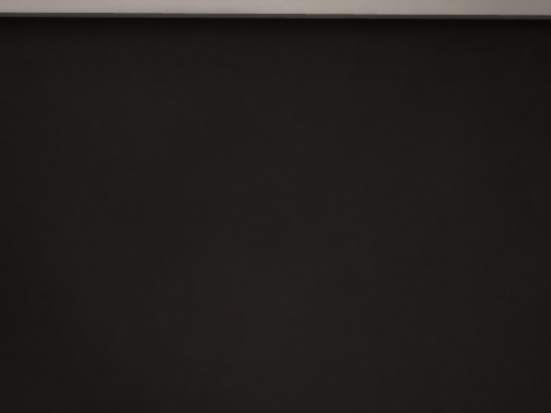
Find the distance between the surface at (x=441, y=330) and the camera.
a: 21.7 cm
b: 10.4 cm
a
i need the depth for the surface at (x=245, y=305)
a: 20.7 cm
b: 13.8 cm
a
Can you estimate how far the surface at (x=94, y=173) is from the surface at (x=12, y=405)?
a: 20.2 cm
b: 11.4 cm
c: 6.4 cm
c
How far is the surface at (x=311, y=90) away from the surface at (x=523, y=329)?
a: 13.2 cm
b: 19.8 cm
c: 8.9 cm
d: 5.9 cm
c
How far is the surface at (x=311, y=90) from me, looking through this camera?
a: 67.8 cm
b: 37.5 cm
c: 11.5 cm
d: 20.7 cm
d
Find the real distance, not the image one, between the surface at (x=319, y=4) and the surface at (x=441, y=330).
a: 4.6 cm
b: 9.3 cm
b
